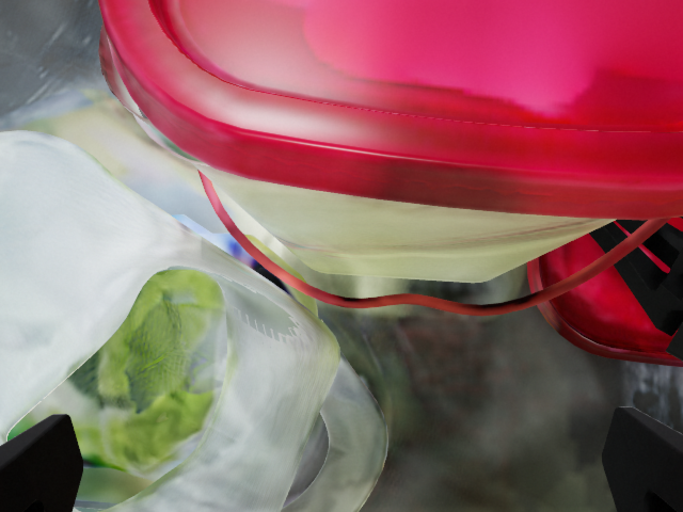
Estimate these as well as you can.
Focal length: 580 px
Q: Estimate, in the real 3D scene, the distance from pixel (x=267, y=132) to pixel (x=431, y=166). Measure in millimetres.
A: ~35 mm
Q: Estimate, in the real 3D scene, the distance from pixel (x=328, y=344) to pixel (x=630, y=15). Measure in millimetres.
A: ~168 mm
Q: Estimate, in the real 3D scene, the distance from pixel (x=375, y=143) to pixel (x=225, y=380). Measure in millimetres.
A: ~164 mm
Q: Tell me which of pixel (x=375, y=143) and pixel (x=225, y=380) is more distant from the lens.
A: Pixel (x=225, y=380) is further.
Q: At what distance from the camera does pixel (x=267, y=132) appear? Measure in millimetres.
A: Somewhere near 121 mm.
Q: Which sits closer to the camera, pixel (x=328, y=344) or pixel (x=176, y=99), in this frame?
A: Pixel (x=176, y=99) is the nearer one.
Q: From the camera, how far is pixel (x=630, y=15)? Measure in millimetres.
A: Pixel (x=630, y=15) sits about 139 mm away.
